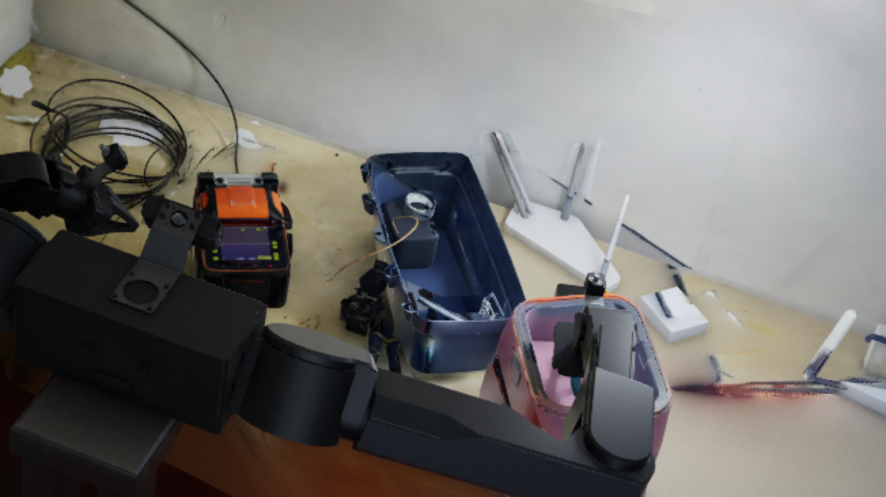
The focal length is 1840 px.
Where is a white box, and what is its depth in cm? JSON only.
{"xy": [669, 310], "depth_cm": 292.8}
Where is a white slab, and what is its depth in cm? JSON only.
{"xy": [564, 239], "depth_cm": 302.7}
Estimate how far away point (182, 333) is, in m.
2.02
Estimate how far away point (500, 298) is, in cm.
278.5
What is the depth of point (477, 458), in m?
2.06
